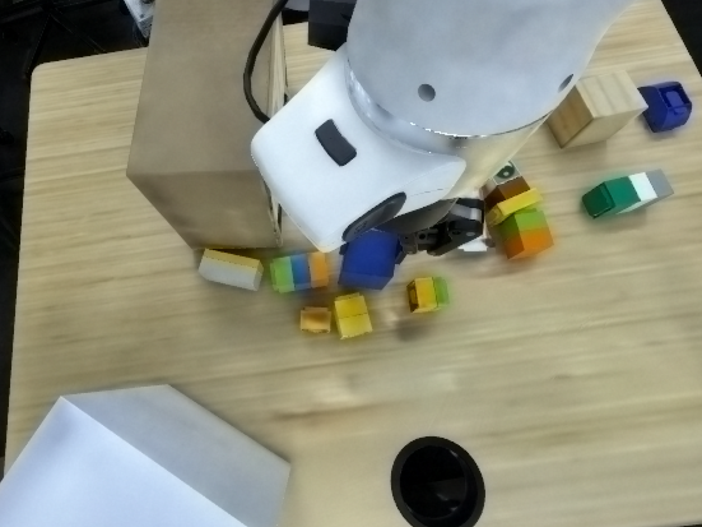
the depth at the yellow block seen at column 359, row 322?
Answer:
34.6 cm
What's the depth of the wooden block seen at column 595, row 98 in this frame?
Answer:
43.9 cm
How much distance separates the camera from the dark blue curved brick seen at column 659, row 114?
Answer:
48.7 cm
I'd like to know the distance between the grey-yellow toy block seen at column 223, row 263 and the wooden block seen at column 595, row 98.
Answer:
45.6 cm
